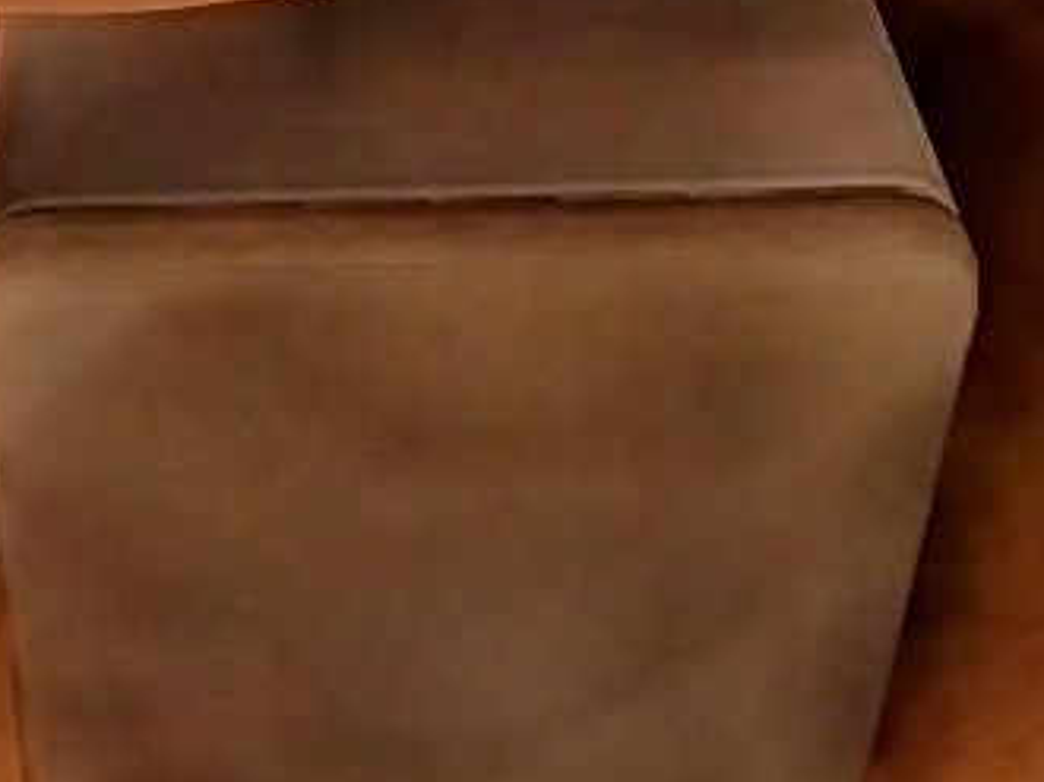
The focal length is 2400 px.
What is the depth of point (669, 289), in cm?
12.4
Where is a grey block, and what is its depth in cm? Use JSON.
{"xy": [472, 270], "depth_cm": 12.3}
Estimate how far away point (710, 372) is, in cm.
12.7
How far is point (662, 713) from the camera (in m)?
0.15
